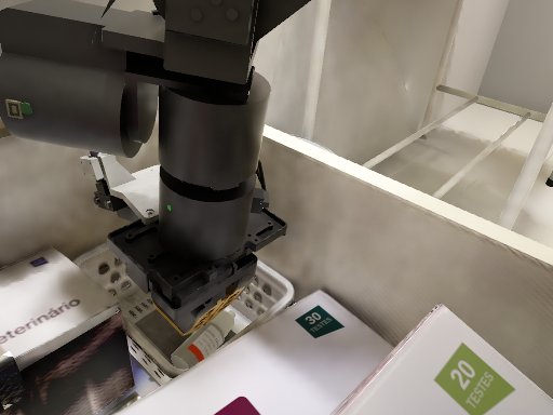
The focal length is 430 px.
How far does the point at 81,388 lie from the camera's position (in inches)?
11.92

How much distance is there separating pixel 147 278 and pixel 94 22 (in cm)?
13.6

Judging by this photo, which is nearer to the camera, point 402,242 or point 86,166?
point 402,242

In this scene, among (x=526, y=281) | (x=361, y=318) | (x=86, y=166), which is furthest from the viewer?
(x=361, y=318)

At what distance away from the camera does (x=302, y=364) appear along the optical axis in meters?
0.285

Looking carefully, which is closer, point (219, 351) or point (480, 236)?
point (480, 236)

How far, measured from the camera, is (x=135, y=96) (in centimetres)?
20.9

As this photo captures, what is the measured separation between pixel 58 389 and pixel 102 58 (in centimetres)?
21.7

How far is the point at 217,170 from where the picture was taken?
0.731 ft

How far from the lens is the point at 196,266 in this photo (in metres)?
0.262

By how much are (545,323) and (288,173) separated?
18.5 cm

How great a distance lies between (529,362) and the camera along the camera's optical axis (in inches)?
9.86

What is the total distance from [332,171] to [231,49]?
136mm

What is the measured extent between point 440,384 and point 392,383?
2.0cm

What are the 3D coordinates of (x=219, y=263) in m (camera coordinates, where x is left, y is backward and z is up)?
(0.035, -0.267, -0.034)

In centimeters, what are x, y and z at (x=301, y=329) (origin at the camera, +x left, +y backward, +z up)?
(-1.8, -31.0, -8.7)

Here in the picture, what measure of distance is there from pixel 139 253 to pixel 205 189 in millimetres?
61

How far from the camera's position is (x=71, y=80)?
0.666 feet

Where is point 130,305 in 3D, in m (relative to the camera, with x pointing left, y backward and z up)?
(0.137, -0.406, -0.092)

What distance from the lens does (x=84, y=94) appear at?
8.01 inches

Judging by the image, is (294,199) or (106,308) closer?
(106,308)

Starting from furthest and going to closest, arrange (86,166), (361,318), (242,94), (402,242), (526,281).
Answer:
(361,318)
(86,166)
(402,242)
(526,281)
(242,94)

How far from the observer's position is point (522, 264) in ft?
0.757
